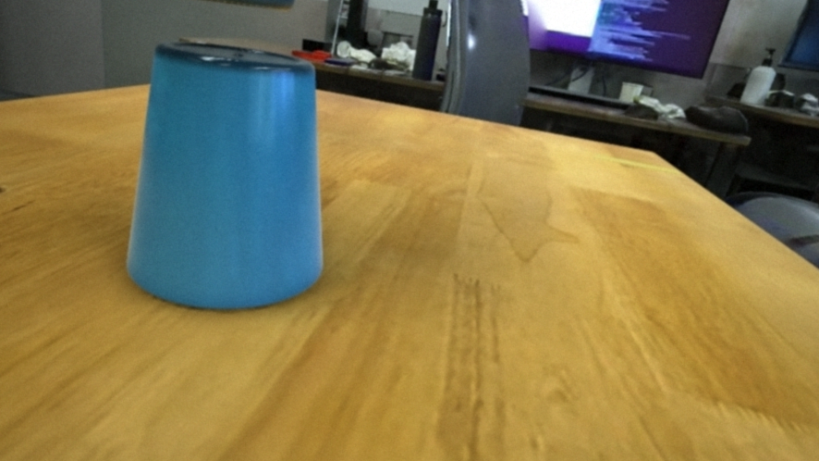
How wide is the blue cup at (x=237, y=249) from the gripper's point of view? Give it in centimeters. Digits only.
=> 6.3
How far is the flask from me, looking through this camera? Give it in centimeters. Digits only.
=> 166.6
